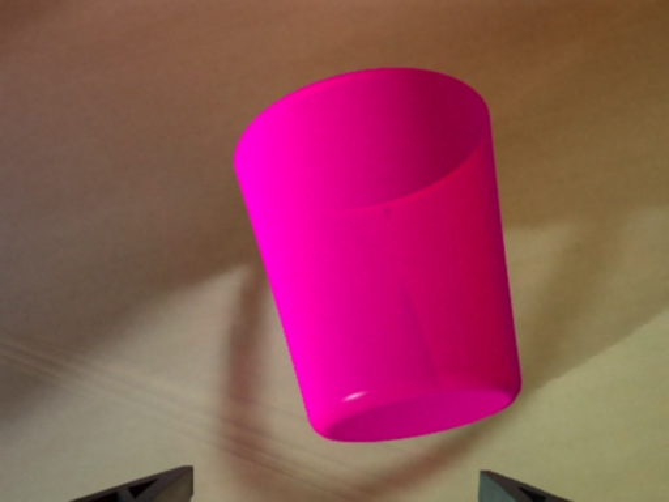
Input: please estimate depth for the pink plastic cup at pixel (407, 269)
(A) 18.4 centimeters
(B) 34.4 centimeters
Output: (A) 18.4 centimeters
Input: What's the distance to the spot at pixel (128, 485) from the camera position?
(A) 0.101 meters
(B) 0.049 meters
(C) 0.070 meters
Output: (A) 0.101 meters
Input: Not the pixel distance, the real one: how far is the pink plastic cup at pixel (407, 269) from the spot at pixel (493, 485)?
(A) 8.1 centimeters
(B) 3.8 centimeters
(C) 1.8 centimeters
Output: (A) 8.1 centimeters
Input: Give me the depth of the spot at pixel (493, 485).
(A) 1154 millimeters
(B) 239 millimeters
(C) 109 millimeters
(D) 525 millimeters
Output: (C) 109 millimeters
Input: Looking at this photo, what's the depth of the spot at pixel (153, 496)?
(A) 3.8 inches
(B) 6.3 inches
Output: (A) 3.8 inches
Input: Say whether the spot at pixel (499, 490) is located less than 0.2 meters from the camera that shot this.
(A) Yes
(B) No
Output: (A) Yes
